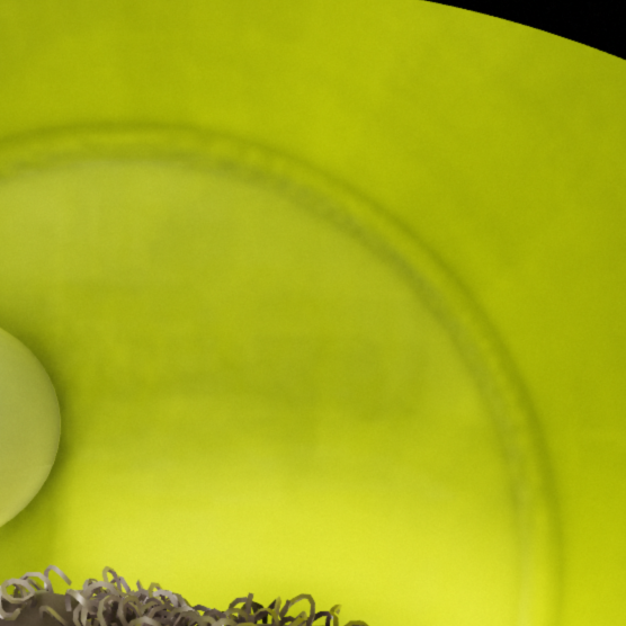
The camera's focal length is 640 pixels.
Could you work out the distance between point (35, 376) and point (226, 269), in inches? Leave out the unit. 2.3
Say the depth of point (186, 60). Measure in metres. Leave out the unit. 0.150
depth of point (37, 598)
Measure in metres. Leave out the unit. 0.095
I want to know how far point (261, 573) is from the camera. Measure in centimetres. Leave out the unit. 15.9
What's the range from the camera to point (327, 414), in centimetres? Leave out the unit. 17.2
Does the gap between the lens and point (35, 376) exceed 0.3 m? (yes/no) no
